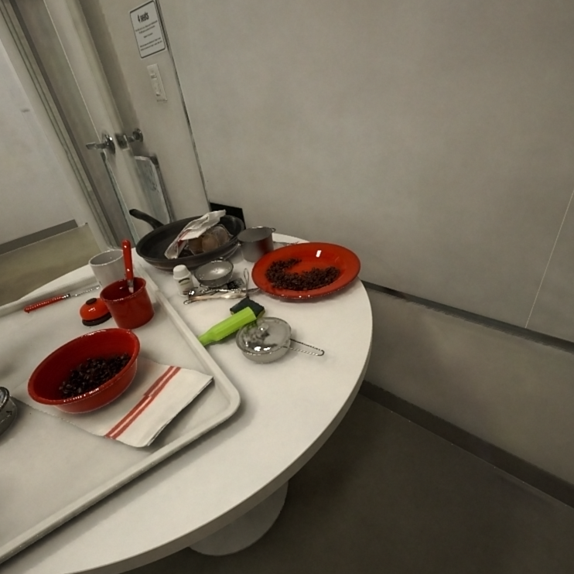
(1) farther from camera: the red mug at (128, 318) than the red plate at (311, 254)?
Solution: No.
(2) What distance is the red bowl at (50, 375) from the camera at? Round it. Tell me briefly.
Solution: Looks like 0.53 metres.
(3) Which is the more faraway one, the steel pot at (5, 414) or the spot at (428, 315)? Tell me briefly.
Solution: The spot at (428, 315) is the more distant one.
